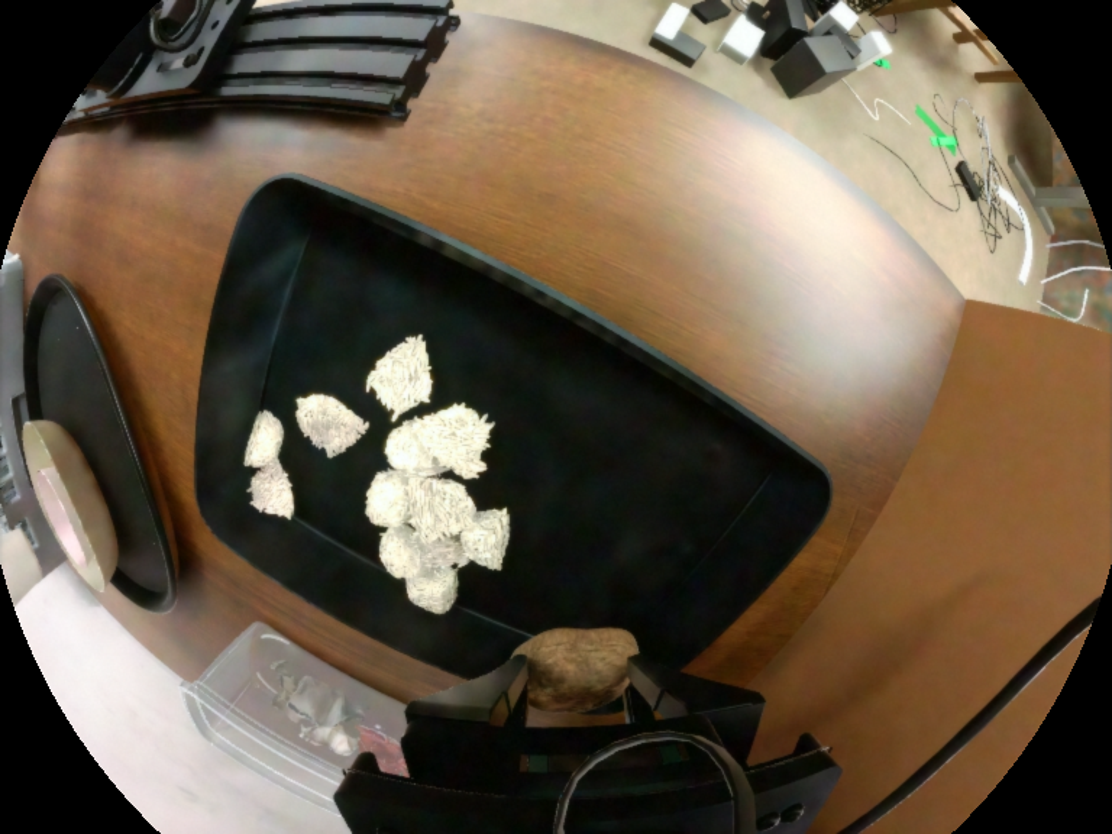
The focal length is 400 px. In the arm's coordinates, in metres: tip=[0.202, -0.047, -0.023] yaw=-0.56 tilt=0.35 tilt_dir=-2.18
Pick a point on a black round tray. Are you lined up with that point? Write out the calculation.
Black round tray: pixel (110, 407)
Where the gripper would land: (573, 576)
Gap right in the picture ~ -0.369 m
Gap up in the picture ~ 0.097 m
Picture right, in the arm's axes = (cos(yaw), sin(yaw)) = (cos(-0.56), sin(-0.56)) = (0.847, -0.531)
Picture up, in the arm's axes = (-sin(yaw), cos(yaw)) = (0.531, 0.847)
Move = gap right * picture right + gap up * picture up = -0.369 * (0.847, -0.531) + 0.097 * (0.531, 0.847) = (-0.261, 0.278) m
New position = tip + move = (0.202, -0.047) + (-0.261, 0.278) = (-0.059, 0.231) m
Distance to move = sqrt((-0.261)**2 + 0.278**2) = 0.381 m
Lined up (within 0.02 m)? 0.381 >= 0.02, so no
